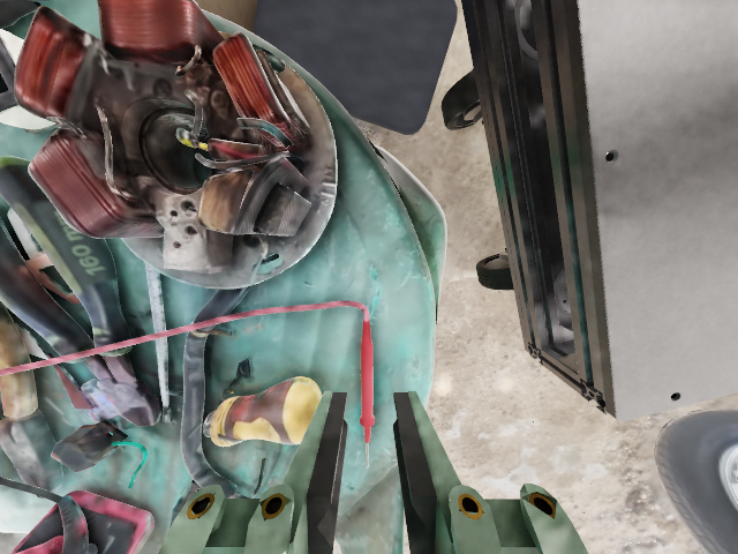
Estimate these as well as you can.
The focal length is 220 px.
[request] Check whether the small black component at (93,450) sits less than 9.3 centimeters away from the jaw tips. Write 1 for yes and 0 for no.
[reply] 0
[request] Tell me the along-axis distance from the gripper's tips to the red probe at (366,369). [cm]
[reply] 2.1 centimeters
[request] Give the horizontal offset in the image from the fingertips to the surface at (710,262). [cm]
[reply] right 30.2 centimeters
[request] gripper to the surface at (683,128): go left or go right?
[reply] right
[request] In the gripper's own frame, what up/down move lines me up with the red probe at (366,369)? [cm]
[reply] up 1.2 centimeters
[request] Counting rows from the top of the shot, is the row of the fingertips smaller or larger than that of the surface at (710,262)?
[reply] larger
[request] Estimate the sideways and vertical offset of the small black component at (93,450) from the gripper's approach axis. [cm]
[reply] left 18.2 centimeters, down 4.6 centimeters
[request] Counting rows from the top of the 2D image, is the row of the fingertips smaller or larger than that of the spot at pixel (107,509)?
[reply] smaller
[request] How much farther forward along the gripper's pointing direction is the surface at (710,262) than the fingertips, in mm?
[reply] 87 millimeters
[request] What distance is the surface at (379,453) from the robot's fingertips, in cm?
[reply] 7.2 centimeters
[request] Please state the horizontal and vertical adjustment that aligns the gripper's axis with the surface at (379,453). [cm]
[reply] right 0.7 centimeters, down 6.1 centimeters
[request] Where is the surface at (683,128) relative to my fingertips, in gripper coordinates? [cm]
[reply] right 24.5 centimeters, up 18.0 centimeters, forward 7.6 centimeters
